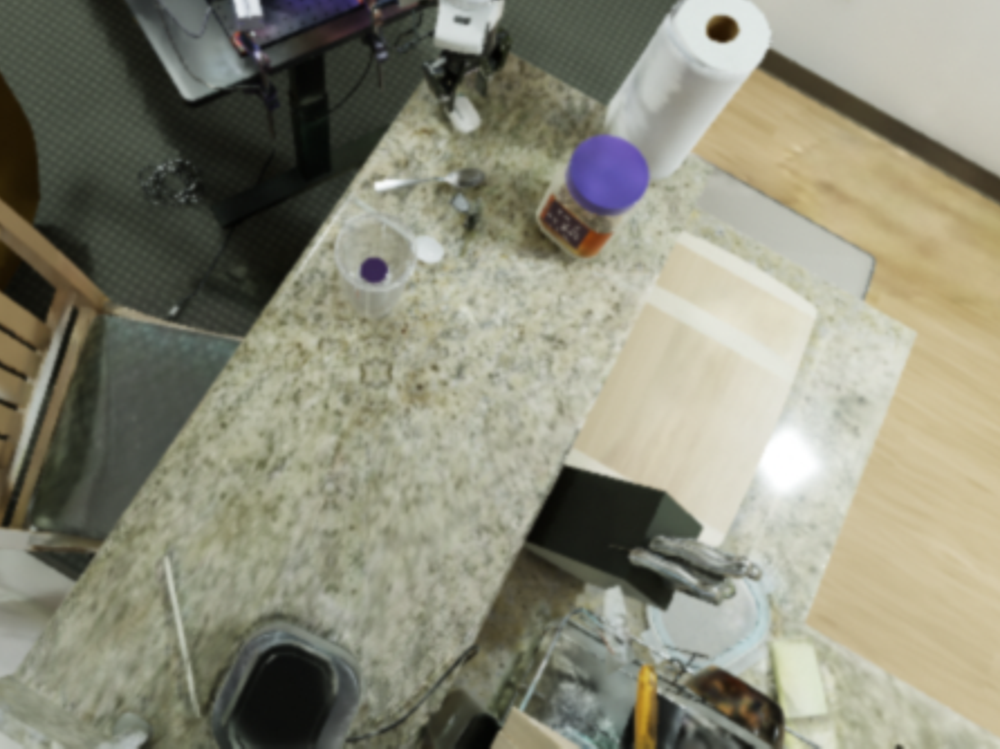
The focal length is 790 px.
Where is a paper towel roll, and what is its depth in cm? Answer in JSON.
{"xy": [676, 88], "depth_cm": 107.3}
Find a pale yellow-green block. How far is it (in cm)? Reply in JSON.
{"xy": [803, 685], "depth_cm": 118.9}
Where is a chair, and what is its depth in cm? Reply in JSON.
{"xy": [90, 449], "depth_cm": 139.7}
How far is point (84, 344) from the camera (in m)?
1.469
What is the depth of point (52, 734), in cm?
89.0
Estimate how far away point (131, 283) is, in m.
2.127
